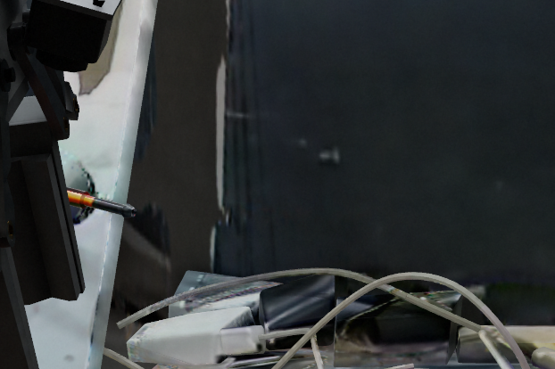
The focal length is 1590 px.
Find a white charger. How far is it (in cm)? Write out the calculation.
Position in the image: (194, 340)
Edges: (127, 349), (264, 330)
Apparent span = √((264 - 127)² + (349 - 330)²) = 138 px
True span ≈ 7.7 cm
Distance = focal length × true span / apparent span = 1590 × 7.7 / 138 = 88.7 cm
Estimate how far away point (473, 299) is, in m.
0.789
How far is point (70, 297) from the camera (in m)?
0.581
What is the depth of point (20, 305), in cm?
51.1
